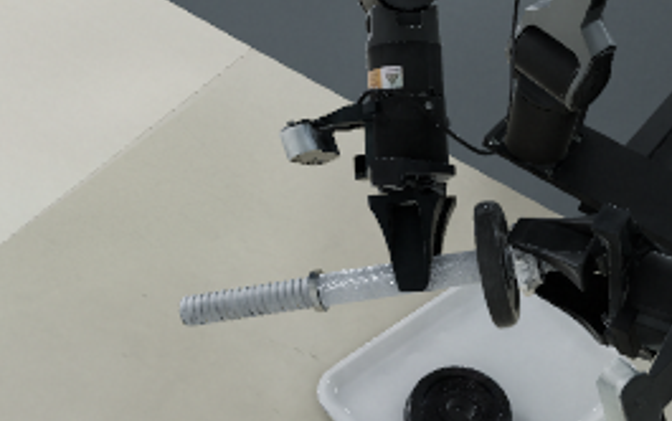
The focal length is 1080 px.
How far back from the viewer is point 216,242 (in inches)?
44.31

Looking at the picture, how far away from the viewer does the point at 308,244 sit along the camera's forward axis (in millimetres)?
1129

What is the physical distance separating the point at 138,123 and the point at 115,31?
0.553ft

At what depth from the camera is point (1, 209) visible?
114.2 centimetres

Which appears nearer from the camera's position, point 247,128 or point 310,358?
point 310,358

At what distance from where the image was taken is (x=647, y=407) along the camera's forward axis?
0.689 meters

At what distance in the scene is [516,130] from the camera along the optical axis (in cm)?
114.5

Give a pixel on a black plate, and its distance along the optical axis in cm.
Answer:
(480, 394), 98.0 cm

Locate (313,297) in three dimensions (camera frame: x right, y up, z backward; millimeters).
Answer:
(-17, -66, -812)

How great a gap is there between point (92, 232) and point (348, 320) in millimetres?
285

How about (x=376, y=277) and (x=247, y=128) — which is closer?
(x=376, y=277)

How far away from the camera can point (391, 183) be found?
0.730 m

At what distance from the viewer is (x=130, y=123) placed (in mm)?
1237

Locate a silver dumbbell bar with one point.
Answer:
(234, 300)

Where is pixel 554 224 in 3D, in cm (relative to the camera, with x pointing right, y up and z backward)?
(15.2, -1.0, -74.9)

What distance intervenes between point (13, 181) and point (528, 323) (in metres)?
0.565

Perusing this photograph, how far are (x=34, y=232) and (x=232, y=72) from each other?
12.61 inches

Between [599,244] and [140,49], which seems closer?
[599,244]

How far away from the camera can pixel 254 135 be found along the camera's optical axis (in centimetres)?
123.3
